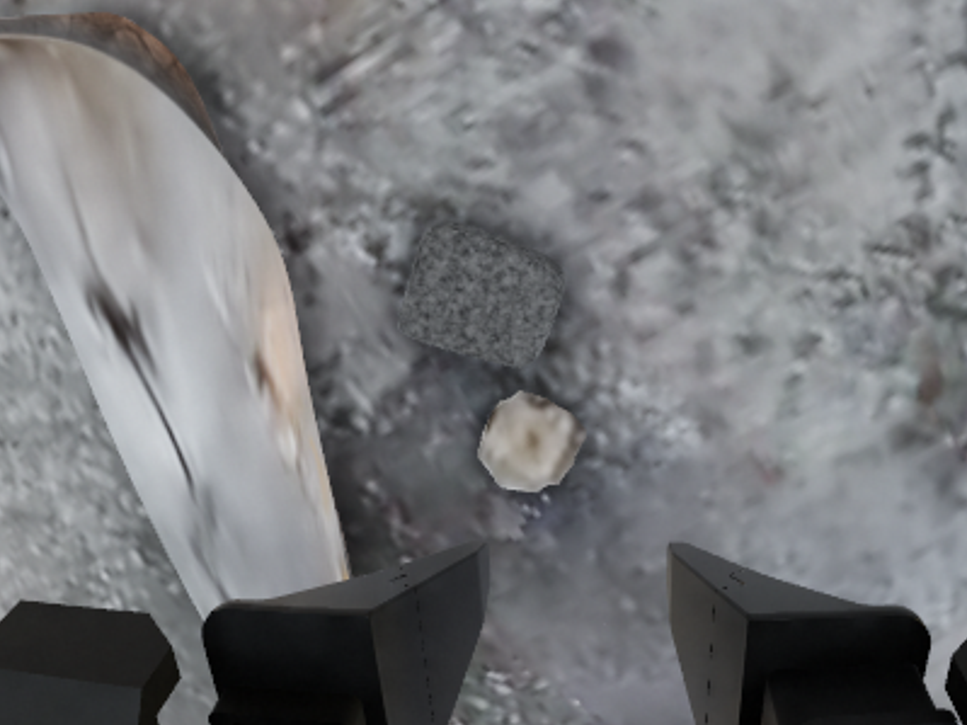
Prompt: Determine whether the buff pebble at x=517, y=435 is narrower than 70 millimetres. True or false?
Response: true

